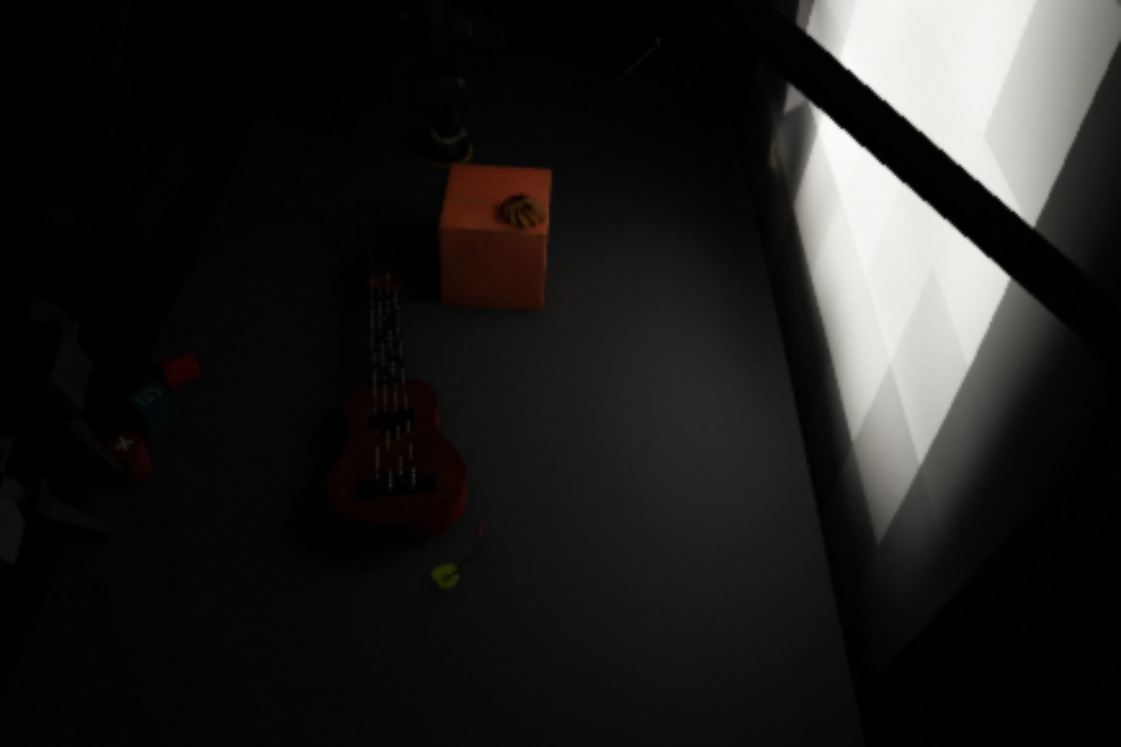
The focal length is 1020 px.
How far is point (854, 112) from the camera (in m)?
0.452
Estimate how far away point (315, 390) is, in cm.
91.5
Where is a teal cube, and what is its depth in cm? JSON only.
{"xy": [155, 410], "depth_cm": 85.3}
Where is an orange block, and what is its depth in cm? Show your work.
Pixel: (467, 233)
Edge pixels: (487, 308), (497, 167)
Size in pixels = sqrt((497 - 487)^2 + (308 - 167)^2) = 141 px
Physical size ≈ 13.9 cm
Depth = focal length * physical size / size in pixels = 1020 * 13.9 / 141 = 100.6 cm
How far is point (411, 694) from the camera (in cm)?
70.8
